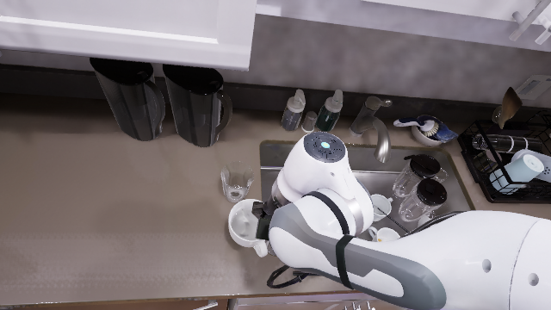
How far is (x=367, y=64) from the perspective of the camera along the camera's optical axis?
3.290ft

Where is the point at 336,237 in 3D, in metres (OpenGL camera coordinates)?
(0.076, -0.103, -0.386)

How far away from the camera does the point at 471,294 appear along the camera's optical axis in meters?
0.289

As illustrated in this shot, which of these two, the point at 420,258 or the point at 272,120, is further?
the point at 272,120

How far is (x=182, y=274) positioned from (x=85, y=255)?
0.789ft

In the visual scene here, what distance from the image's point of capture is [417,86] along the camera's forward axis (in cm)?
110.4

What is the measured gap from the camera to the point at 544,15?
52.3 centimetres

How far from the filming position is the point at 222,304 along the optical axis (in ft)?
3.081

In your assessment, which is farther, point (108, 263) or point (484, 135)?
point (484, 135)

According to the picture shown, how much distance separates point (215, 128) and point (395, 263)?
2.329ft

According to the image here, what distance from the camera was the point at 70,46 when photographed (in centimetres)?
50.9

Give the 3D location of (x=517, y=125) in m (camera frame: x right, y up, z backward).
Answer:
(0.909, 0.111, -1.152)

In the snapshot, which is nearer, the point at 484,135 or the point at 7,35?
the point at 7,35

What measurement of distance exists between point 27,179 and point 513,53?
1520 mm

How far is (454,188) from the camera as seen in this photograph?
113.0cm

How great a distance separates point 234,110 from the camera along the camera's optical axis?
109.8cm

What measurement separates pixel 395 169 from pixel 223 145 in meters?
0.736
